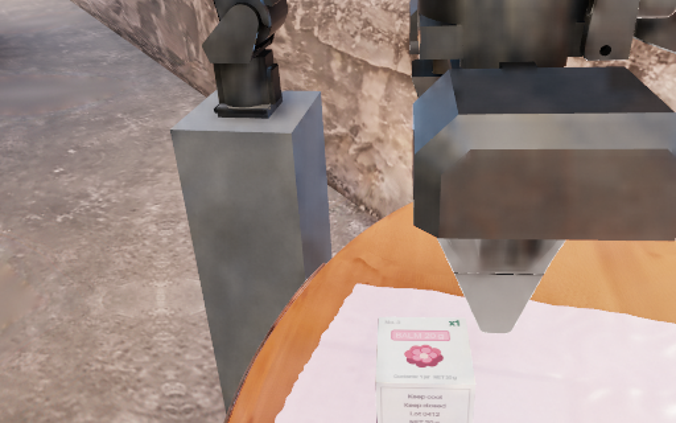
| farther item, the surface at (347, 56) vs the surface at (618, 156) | the surface at (347, 56) |
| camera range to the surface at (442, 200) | 13 cm |
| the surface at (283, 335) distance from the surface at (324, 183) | 46 cm |
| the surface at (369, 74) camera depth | 151 cm |
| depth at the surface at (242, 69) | 67 cm |
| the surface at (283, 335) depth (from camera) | 36 cm |
